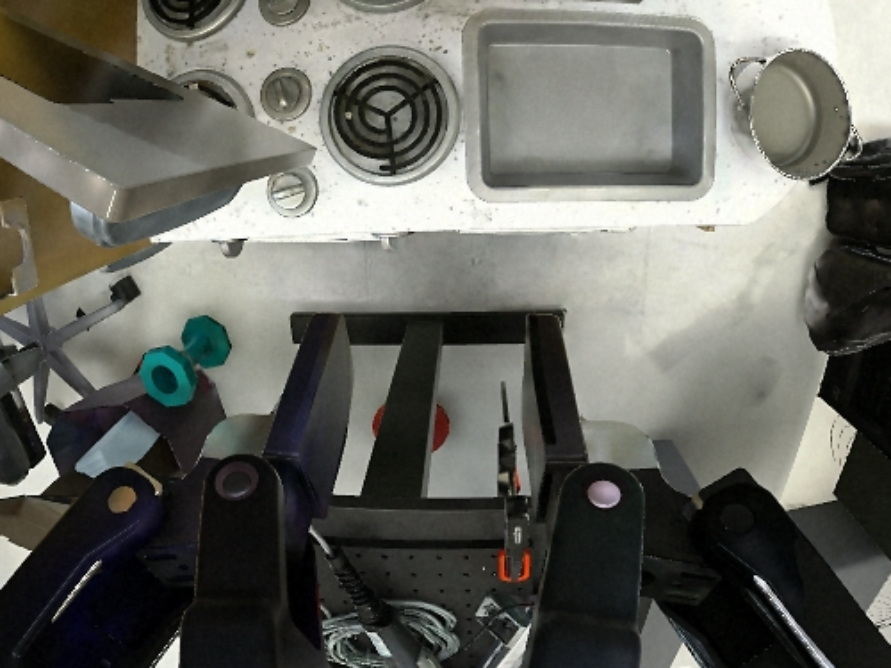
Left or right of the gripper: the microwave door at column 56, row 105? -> left
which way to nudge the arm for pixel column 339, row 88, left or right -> left
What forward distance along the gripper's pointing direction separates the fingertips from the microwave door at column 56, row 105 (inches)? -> approx. 1.4 in
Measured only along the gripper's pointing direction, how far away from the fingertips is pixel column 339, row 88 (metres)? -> approx. 0.396 m
